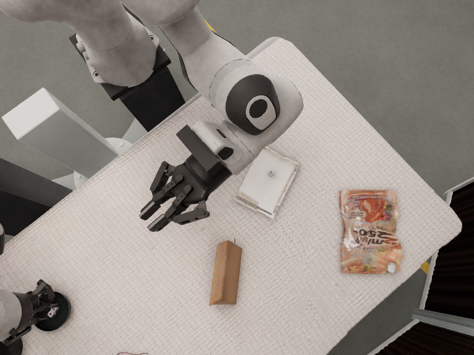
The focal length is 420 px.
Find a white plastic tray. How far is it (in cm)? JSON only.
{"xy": [269, 196], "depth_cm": 93.7}
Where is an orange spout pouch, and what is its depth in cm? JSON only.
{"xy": [366, 210], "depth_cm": 91.2}
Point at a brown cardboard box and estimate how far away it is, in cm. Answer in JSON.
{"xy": [226, 248], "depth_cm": 82.7}
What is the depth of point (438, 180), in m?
1.62
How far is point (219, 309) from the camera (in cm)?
88.9
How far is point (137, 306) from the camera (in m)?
0.90
